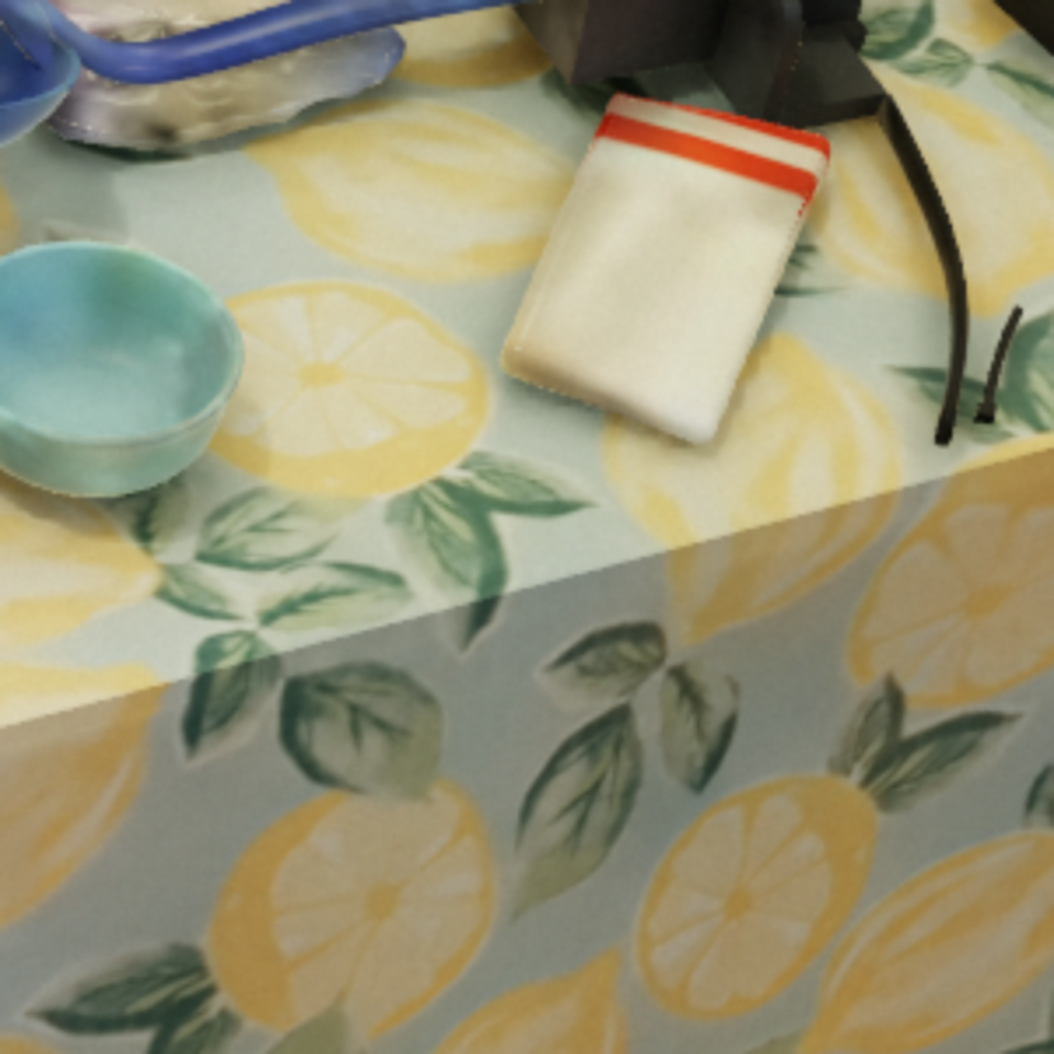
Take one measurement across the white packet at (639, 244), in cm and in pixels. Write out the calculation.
Actual span ≈ 5.4 cm
Edges: (560, 210), (770, 300)
Span in the image = √((770 - 560)² + (300 - 210)²) = 228 px
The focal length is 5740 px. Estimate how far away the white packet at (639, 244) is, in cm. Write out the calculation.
Distance from the camera = focal length · actual span / span in the image = 5740 · 5.4 / 228 = 135.9 cm
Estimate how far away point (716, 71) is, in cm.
142.9
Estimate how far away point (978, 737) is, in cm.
141.8
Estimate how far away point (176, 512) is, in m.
1.31
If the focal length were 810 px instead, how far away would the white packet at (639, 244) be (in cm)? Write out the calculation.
Distance from the camera = focal length · actual span / span in the image = 810 · 5.4 / 228 = 19.2 cm
